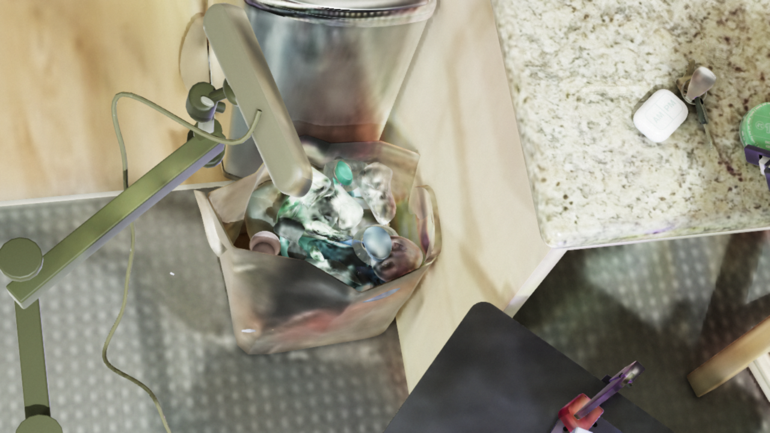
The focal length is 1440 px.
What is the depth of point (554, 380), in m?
1.701
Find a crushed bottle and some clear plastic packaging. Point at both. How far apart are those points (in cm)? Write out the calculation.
Crushed bottle: at (383, 239), depth ≈ 214.3 cm
Clear plastic packaging: at (378, 187), depth ≈ 223.2 cm
Difference in the image plane ≈ 7.9 cm
Depth difference = 223.2 - 214.3 = 8.9 cm
Total distance = sqrt(difference in the image plane^2 + depth difference^2) = sqrt(7.9^2 + 8.9^2) = 11.9 cm
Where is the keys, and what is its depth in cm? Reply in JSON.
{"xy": [693, 81], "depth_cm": 158.6}
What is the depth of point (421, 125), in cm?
215.3
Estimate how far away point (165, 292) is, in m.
2.433
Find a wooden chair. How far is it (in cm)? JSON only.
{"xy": [732, 360], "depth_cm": 234.9}
